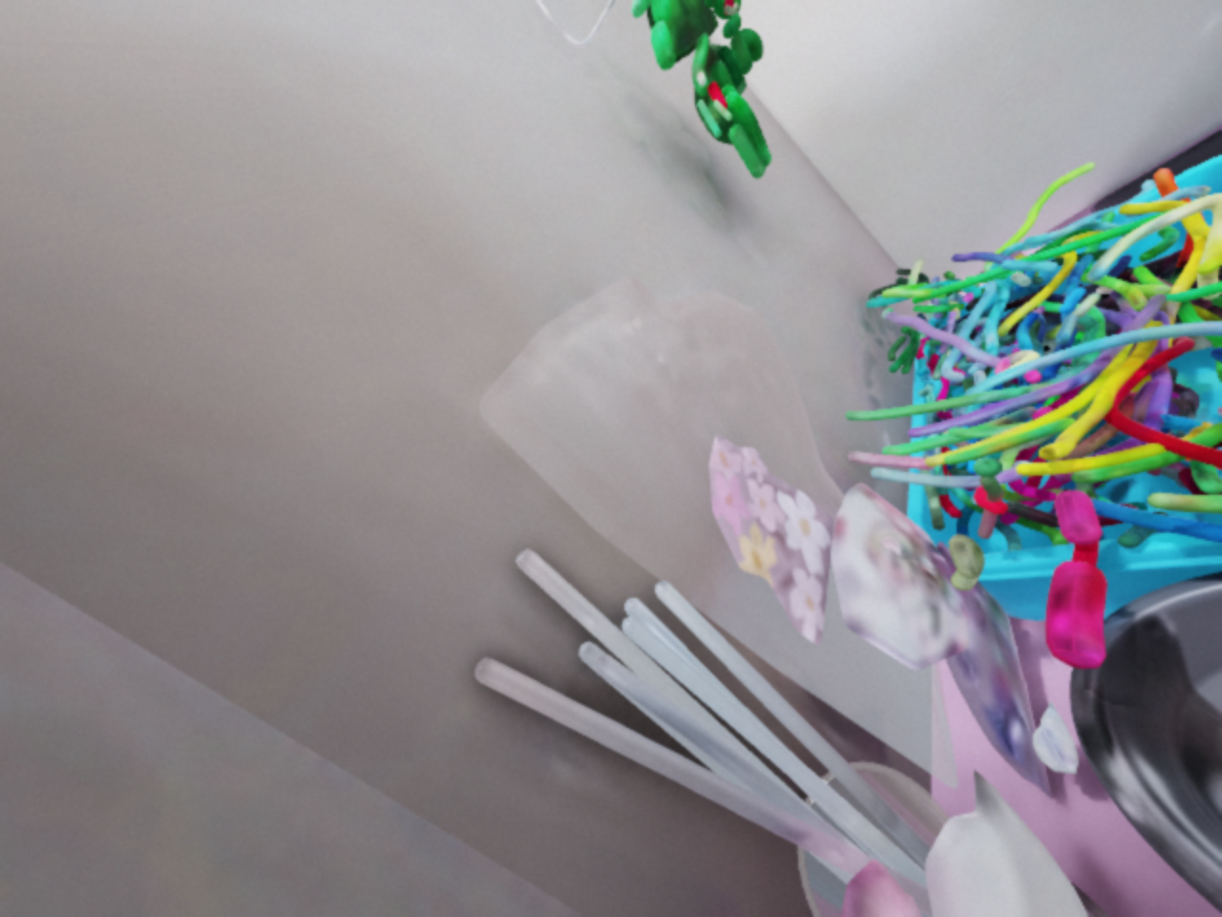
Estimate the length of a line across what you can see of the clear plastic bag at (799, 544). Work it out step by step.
Physical size ≈ 31.6 cm
Edge pixels: (566, 311), (1051, 797)
Size in the image = √((1051 - 566)² + (797 - 311)²) = 687 px
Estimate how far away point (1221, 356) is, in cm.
21.9
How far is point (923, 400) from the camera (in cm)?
35.5
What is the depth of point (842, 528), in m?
0.202
